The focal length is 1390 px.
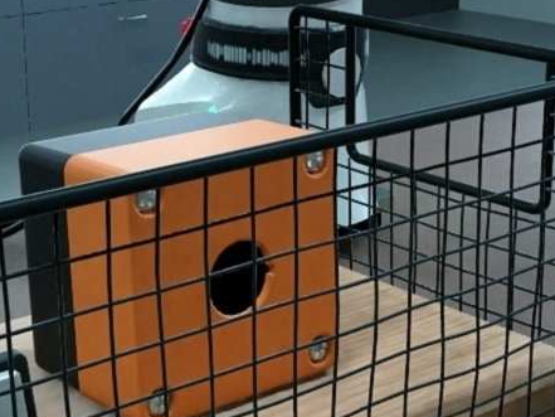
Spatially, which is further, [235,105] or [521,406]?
[235,105]

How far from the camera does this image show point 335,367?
34.8 cm

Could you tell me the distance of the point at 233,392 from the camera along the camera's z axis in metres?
0.401

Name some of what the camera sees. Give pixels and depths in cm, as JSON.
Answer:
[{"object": "black wire shelf", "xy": [444, 398], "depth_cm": 40.9}]

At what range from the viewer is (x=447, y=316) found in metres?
0.470

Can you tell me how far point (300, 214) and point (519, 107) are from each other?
1.088m

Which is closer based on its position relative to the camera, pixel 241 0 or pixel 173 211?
pixel 173 211

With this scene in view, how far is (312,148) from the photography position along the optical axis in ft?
1.058

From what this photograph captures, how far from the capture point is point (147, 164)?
37.5 centimetres

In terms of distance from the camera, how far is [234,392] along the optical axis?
401mm

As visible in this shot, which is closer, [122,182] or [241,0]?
[122,182]

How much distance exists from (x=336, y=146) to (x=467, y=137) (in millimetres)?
1026

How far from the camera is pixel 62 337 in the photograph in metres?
0.291

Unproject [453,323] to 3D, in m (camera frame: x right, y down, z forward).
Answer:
(0.059, 0.038, 0.465)

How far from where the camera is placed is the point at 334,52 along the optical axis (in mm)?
947

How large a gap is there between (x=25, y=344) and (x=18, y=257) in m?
0.574

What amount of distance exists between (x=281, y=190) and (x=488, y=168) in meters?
0.861

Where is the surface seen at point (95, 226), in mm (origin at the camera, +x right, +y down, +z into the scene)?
(-50, 5, 379)
